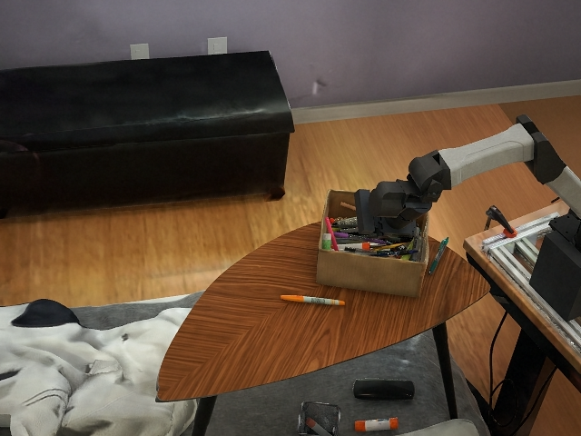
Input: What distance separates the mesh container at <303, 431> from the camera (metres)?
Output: 2.14 m.
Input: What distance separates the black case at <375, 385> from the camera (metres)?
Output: 2.27 m.
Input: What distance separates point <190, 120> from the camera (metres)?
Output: 3.19 m.
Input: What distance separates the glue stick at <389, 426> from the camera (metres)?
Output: 2.17 m.
